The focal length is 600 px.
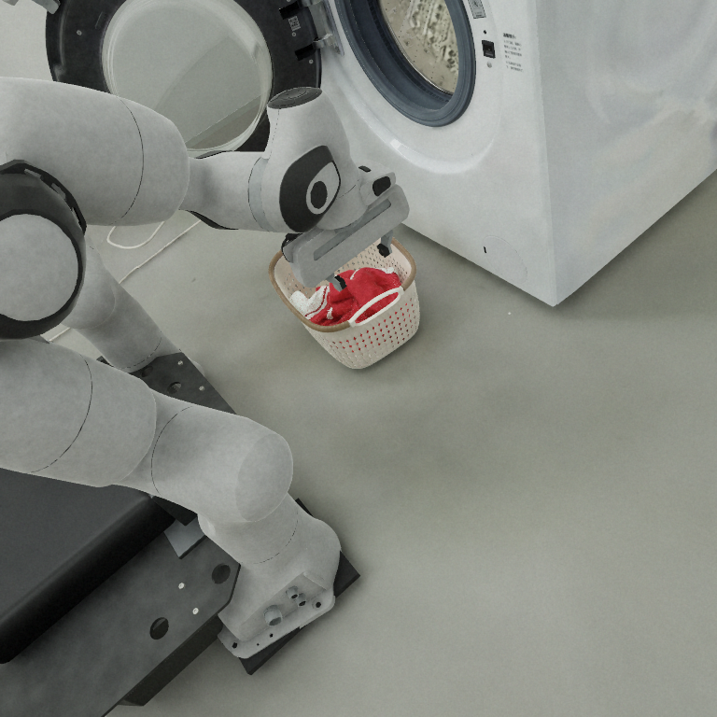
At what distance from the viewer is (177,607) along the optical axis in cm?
78.4

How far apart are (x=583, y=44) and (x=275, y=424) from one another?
30.99 inches

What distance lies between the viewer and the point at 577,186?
0.927 m

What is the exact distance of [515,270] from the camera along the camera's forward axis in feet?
3.587

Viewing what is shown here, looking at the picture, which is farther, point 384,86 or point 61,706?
point 384,86

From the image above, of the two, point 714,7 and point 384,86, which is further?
point 384,86

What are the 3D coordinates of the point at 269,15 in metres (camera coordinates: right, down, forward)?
(-0.155, -0.596, 1.039)

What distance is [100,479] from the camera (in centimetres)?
53.5

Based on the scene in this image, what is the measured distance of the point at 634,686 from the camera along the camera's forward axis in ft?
2.357

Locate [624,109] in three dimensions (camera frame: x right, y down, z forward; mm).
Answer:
(401, -375, 902)

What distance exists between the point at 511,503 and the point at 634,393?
27.2 centimetres

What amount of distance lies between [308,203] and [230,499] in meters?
0.346

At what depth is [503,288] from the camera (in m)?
1.183

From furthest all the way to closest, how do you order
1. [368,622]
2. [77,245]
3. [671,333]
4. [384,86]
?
[384,86] > [671,333] > [368,622] > [77,245]

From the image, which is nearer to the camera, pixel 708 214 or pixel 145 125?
pixel 145 125

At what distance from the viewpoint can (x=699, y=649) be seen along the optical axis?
2.370ft

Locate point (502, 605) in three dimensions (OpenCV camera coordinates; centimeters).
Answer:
(19.8, 33.8, 81.9)

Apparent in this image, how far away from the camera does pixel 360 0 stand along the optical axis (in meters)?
1.055

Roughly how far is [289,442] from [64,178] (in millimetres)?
727

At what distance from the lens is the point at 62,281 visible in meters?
0.389

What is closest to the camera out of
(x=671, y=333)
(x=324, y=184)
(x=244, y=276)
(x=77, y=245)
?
(x=77, y=245)

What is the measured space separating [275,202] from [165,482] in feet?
1.094

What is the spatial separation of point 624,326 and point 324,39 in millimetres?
746
